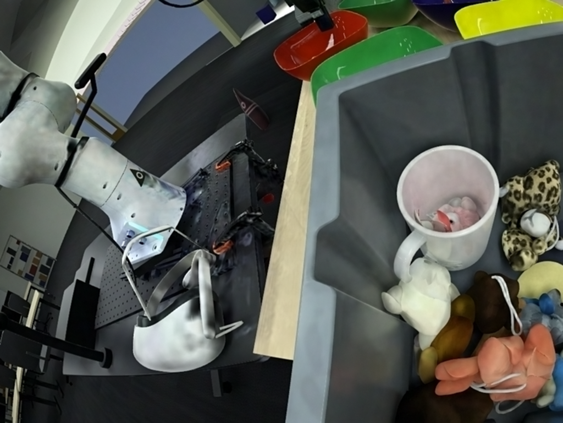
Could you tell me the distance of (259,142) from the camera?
227.7 centimetres

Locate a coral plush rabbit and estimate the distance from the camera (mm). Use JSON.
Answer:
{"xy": [507, 381], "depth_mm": 98}

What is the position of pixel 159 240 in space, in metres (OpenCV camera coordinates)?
(-0.241, 0.058, 0.502)

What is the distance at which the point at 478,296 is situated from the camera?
6.34 inches

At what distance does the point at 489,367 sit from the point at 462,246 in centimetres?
8.7

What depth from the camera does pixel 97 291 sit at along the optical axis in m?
0.72

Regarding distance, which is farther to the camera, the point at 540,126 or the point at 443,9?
the point at 443,9

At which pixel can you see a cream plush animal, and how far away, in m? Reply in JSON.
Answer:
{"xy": [420, 294], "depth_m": 0.177}

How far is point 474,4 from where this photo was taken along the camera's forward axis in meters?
0.27

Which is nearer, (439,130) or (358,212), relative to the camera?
(358,212)

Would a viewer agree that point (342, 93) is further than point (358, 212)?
Yes

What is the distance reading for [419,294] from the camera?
177 mm

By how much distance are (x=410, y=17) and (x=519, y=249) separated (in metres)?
0.54

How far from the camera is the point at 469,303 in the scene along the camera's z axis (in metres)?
0.16

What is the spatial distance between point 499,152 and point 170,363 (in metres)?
0.45

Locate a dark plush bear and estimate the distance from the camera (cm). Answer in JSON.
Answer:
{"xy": [492, 293], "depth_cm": 15.1}

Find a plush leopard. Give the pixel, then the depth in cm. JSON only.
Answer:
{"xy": [533, 226], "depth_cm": 15.5}

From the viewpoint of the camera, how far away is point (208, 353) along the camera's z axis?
0.33 meters

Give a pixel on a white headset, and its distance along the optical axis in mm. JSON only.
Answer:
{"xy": [194, 335], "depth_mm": 315}

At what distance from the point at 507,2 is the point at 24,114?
76.3cm

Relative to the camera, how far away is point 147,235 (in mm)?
352

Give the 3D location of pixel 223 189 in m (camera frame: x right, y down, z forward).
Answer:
(-0.118, -0.044, 0.550)
